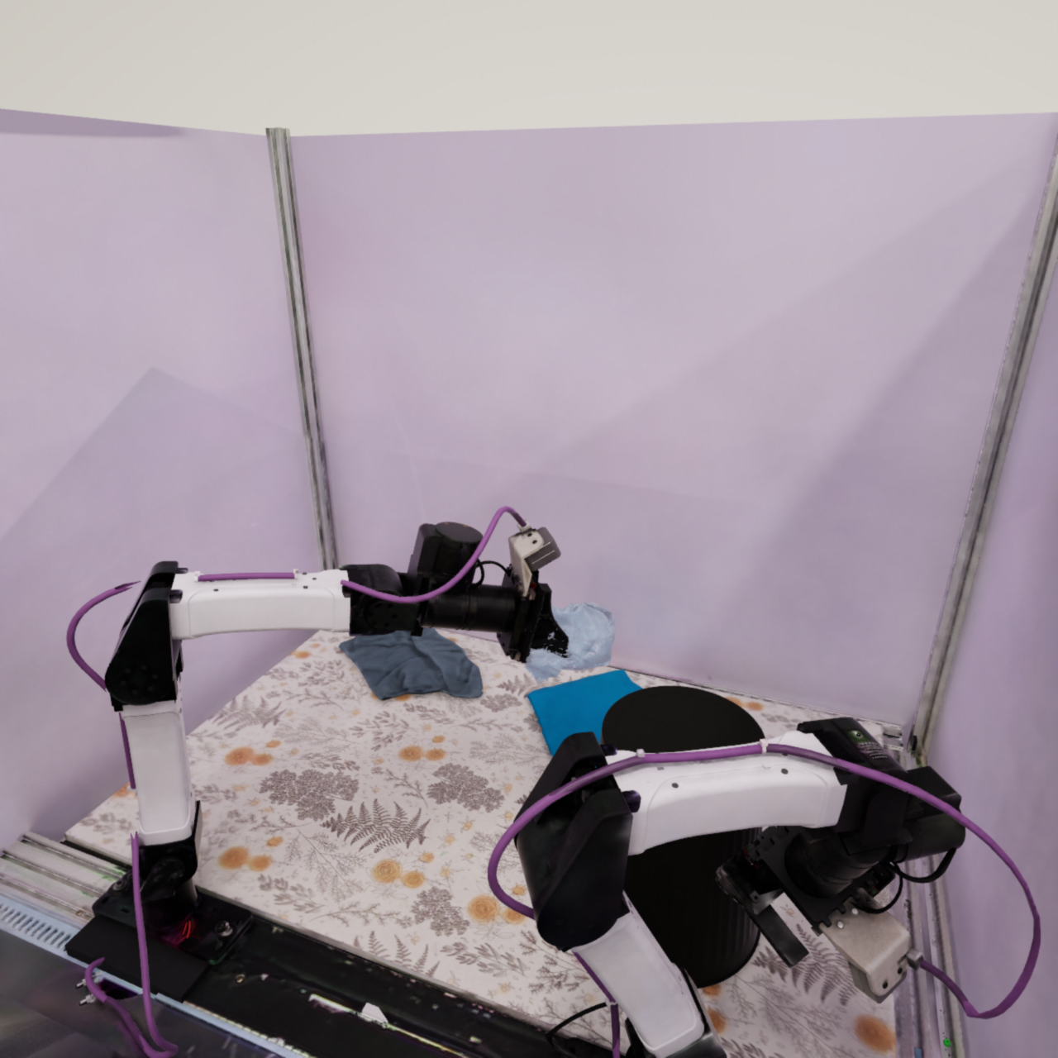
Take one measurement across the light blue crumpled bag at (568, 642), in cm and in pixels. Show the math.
Real span ~ 7.7 cm
Edges: (564, 607), (572, 670)
Span in the image = sqrt((572 - 564)**2 + (670 - 607)**2) = 64 px
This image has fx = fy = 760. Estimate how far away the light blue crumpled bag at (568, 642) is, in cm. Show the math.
Distance from the camera = focal length * real span / span in the image = 760 * 7.7 / 64 = 91.4 cm
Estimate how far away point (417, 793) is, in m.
1.171
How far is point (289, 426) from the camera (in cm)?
151.5
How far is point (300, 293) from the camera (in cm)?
144.4
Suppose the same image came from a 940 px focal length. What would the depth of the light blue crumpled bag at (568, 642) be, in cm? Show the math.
Distance from the camera = focal length * real span / span in the image = 940 * 7.7 / 64 = 113.1 cm
